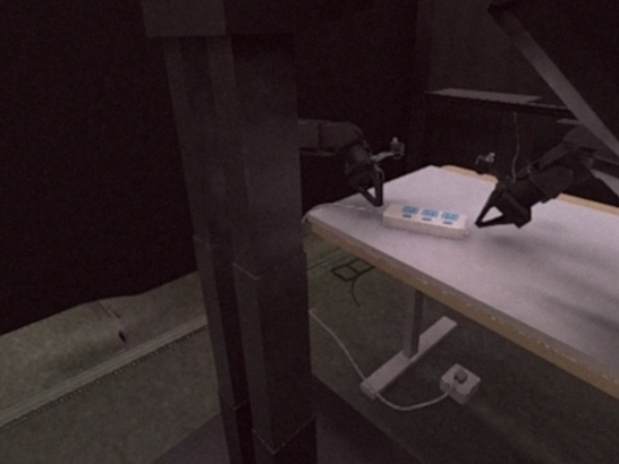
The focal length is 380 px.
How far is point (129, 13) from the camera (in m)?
1.17
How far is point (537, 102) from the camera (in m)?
2.14
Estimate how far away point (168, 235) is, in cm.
145.6
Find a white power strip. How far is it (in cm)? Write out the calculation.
Location: (427, 221)
Edge pixels: (378, 214), (464, 228)
Size in the image = √((464 − 378)² + (228 − 214)²) = 87 px
Physical size ≈ 18.4 cm
Distance = focal length × physical size ÷ size in the image = 380 × 18.4 ÷ 87 = 80.4 cm
